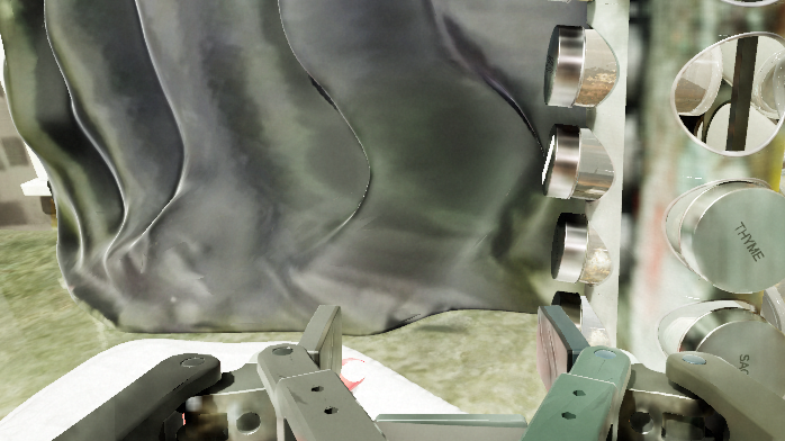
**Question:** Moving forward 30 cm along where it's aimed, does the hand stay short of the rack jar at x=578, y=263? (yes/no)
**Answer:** no

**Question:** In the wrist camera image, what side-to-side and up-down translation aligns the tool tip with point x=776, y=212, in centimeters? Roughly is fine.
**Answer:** right 13, up 3

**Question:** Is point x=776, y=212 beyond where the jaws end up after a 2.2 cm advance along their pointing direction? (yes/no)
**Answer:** yes

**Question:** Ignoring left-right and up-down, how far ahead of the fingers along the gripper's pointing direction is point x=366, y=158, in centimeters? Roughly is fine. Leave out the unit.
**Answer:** 39

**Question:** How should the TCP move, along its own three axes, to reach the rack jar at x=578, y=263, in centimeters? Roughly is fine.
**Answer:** right 8, down 2, forward 15

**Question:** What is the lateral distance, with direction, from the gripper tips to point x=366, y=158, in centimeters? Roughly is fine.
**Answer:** left 7

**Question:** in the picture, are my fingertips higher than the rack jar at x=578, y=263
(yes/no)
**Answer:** no

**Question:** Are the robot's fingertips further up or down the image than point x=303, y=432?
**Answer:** up

